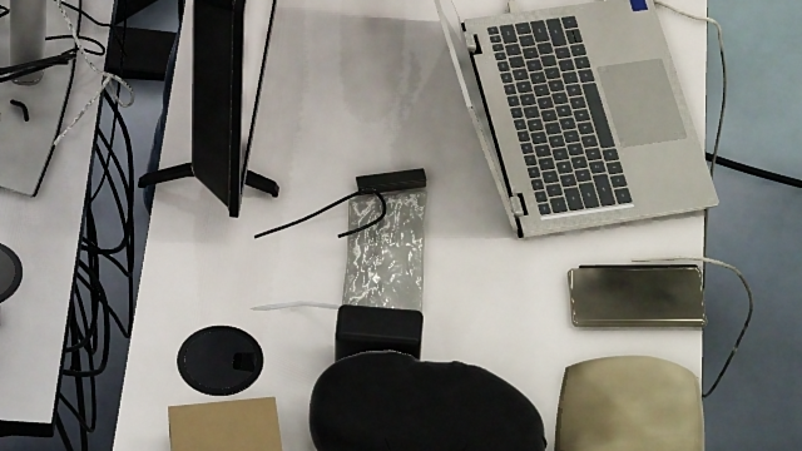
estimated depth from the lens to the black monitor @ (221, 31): 304 centimetres
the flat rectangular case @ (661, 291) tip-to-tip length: 14 centimetres
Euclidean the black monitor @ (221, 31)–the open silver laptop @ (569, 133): 50 centimetres
